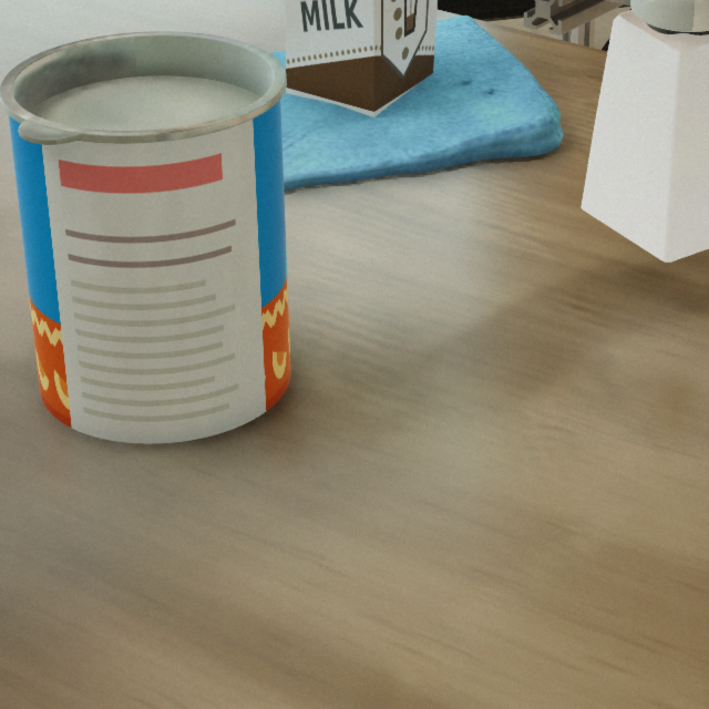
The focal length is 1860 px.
Which is closer: the blue cloth at 476,120, the spot at 253,559?
Answer: the spot at 253,559
which of the spot at 41,7 and the spot at 170,217 does the camera see from farther away
Answer: the spot at 41,7
What's the camera depth reading for the spot at 104,379?
Answer: 44.1 cm
Tell me the distance from the viewpoint to the spot at 120,309.
Answer: 43.0 cm
